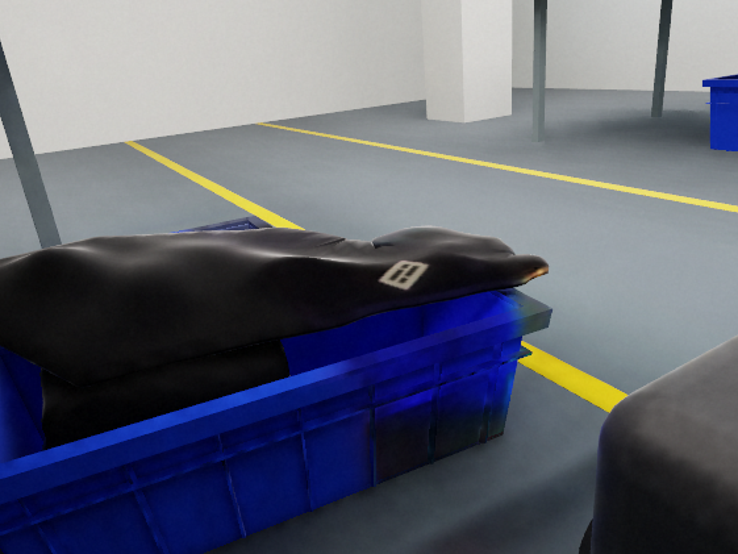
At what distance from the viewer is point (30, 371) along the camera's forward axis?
2.400 feet

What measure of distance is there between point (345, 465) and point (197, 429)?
0.641 feet

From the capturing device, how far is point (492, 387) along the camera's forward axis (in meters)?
0.72

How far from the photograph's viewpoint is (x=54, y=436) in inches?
22.49

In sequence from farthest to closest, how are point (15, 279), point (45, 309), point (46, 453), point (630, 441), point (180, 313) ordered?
point (15, 279) > point (45, 309) > point (180, 313) > point (46, 453) > point (630, 441)

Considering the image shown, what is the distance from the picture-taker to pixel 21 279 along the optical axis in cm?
80.5

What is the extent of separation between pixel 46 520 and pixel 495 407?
0.50 m

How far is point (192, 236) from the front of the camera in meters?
1.01

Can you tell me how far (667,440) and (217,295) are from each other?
522 mm

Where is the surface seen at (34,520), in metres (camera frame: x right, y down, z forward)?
(-0.294, 0.214, 0.523)

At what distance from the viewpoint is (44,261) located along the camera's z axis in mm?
812

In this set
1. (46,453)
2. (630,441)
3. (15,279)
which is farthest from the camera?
(15,279)

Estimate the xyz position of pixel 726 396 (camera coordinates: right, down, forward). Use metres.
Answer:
(0.244, 0.081, 0.389)

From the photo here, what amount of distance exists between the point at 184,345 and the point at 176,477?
0.440 feet

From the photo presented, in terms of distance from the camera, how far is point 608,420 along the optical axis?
0.42m

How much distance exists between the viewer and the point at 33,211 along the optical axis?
128.1cm

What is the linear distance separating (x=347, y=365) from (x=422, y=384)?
0.357 feet

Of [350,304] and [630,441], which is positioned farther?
[350,304]

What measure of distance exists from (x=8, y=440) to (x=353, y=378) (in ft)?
1.24

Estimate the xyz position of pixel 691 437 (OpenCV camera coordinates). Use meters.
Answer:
(0.205, 0.102, 0.365)

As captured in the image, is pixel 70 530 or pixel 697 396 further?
pixel 70 530

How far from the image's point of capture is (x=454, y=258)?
76.2 centimetres

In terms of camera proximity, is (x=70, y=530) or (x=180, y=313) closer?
(x=70, y=530)
